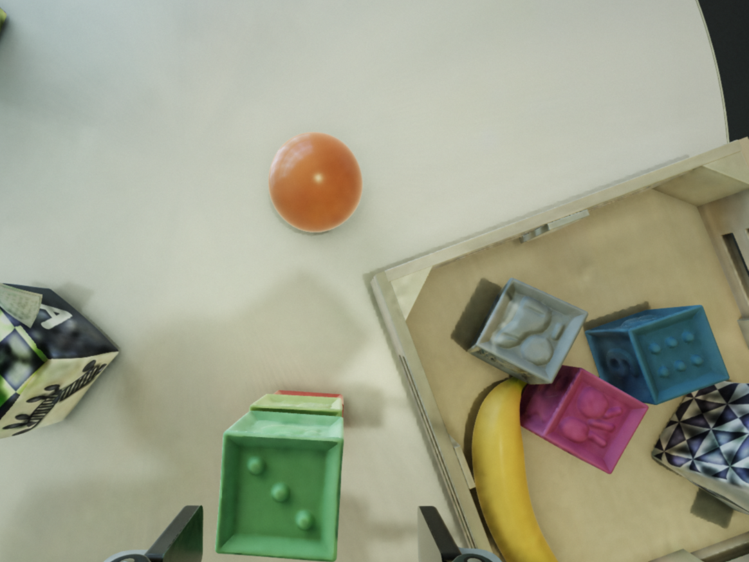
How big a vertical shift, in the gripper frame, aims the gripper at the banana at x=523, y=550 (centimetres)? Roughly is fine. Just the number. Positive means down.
8
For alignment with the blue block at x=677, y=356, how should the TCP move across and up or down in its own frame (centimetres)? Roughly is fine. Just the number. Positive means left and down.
(-25, -5)
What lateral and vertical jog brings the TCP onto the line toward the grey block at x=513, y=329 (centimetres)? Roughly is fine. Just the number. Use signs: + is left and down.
(-13, -7)
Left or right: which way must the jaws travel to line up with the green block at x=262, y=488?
left
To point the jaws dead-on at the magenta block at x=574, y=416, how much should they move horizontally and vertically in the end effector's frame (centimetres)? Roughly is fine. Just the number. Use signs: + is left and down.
(-17, -1)
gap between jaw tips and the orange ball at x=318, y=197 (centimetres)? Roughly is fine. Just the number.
20
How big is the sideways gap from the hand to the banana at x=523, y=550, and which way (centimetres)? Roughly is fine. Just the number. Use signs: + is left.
-14
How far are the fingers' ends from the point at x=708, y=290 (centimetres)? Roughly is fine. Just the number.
37
